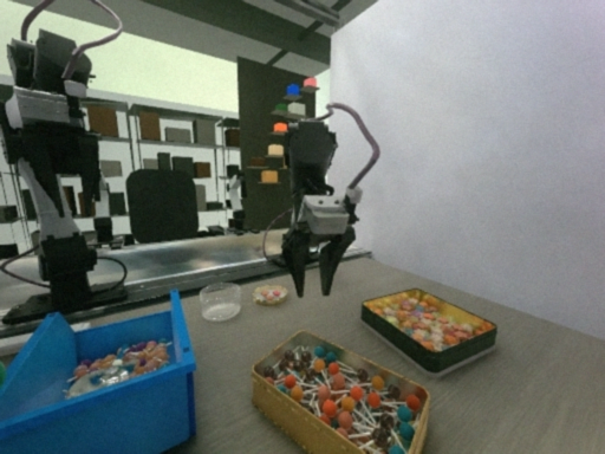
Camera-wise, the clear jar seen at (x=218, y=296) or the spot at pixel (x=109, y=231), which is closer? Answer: It looks like the clear jar seen at (x=218, y=296) is nearer.
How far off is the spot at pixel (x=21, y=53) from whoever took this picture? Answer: Looks like 37.2 centimeters.
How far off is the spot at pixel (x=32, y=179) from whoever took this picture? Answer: The spot at pixel (x=32, y=179) sits about 51.9 centimeters away.
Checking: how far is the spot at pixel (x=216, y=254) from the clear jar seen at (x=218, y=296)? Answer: About 38.6 centimeters apart.
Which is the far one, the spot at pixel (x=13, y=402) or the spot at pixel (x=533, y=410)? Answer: Probably the spot at pixel (x=533, y=410).
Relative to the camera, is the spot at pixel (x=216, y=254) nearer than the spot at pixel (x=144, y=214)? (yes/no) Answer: Yes
